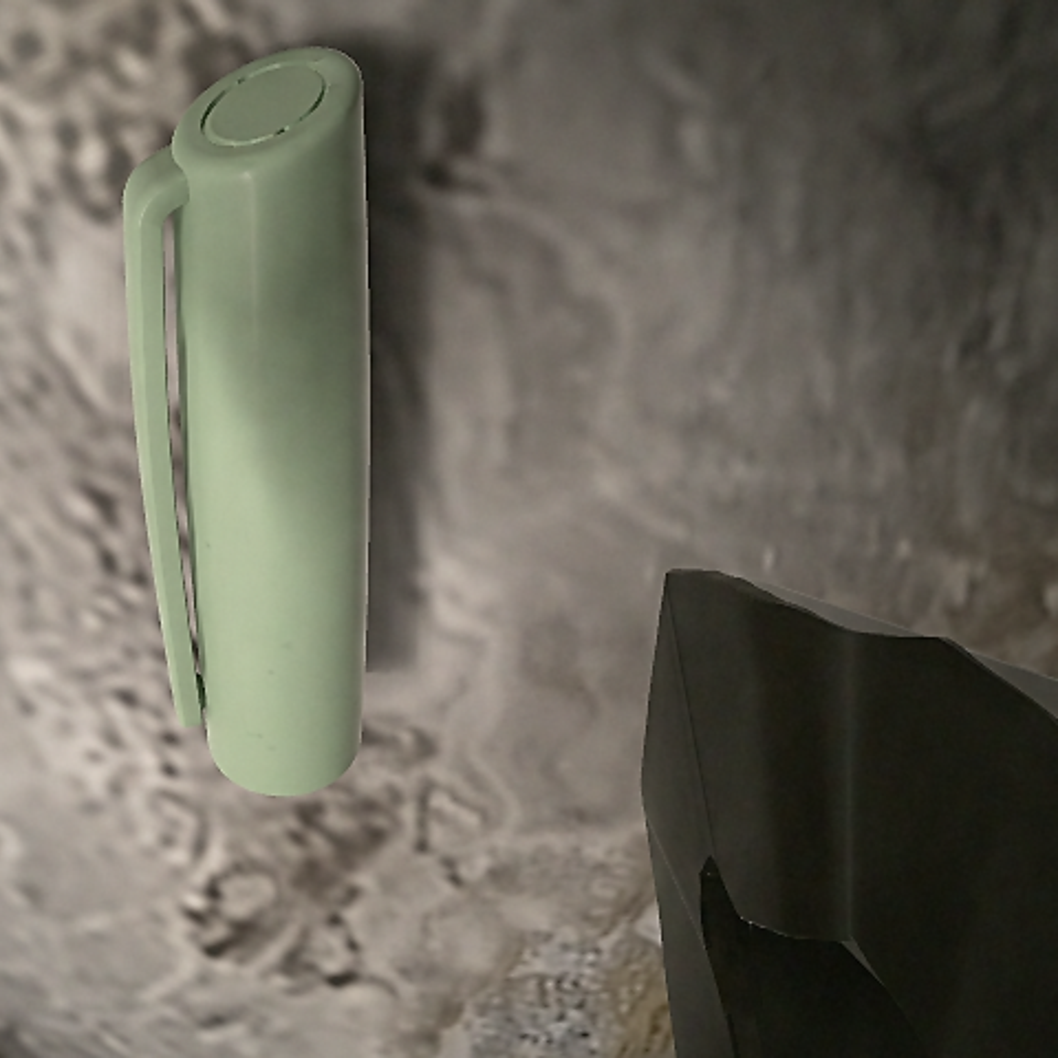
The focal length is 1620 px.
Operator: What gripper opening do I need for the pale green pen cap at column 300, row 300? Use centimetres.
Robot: 1.6 centimetres
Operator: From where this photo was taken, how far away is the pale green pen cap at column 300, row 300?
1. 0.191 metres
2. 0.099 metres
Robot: 2
